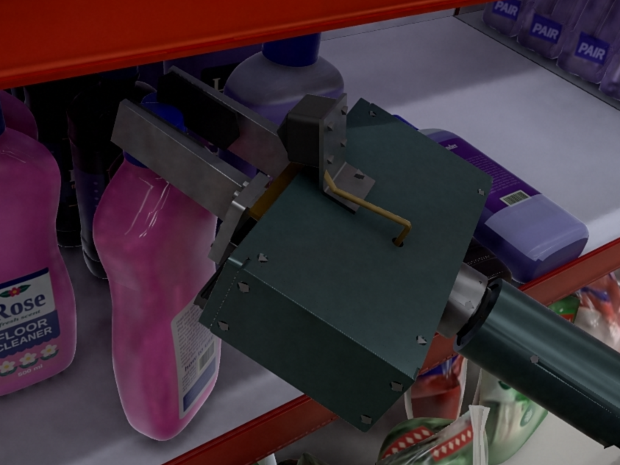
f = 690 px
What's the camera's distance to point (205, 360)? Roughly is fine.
0.44m

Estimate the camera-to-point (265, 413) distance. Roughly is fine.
0.49m

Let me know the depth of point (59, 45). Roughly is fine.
0.22m

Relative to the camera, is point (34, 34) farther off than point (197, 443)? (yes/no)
No

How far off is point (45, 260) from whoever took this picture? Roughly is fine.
0.42m

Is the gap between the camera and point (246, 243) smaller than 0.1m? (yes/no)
No

